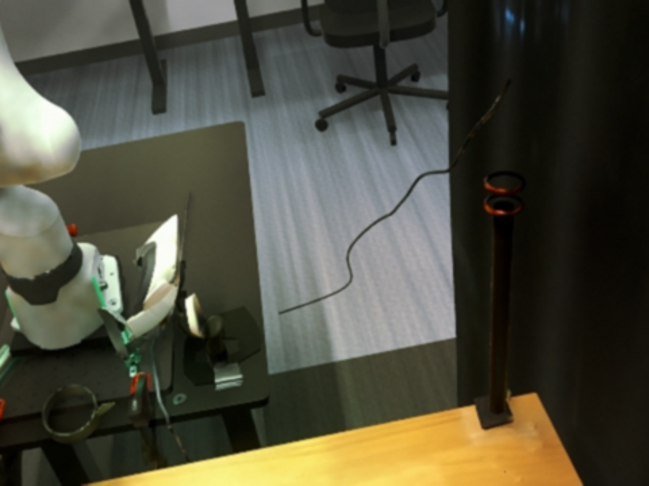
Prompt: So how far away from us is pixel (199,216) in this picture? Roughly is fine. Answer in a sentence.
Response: The distance between the lens and pixel (199,216) is 157 centimetres.

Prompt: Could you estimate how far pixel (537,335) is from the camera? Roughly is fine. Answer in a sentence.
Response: Pixel (537,335) sits 115 centimetres from the camera.

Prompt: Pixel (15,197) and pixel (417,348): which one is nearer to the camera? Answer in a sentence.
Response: Out of pixel (15,197) and pixel (417,348), closest to the camera is pixel (15,197).

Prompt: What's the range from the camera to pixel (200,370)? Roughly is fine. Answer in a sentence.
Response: The range from the camera to pixel (200,370) is 121 centimetres.

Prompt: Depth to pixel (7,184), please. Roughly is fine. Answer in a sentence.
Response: The picture puts pixel (7,184) at a depth of 106 centimetres.

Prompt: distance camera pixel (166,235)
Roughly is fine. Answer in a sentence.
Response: The camera depth at pixel (166,235) is 112 centimetres.

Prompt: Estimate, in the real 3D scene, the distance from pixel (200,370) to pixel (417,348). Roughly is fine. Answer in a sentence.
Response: A straight line from pixel (200,370) to pixel (417,348) would be 125 centimetres long.

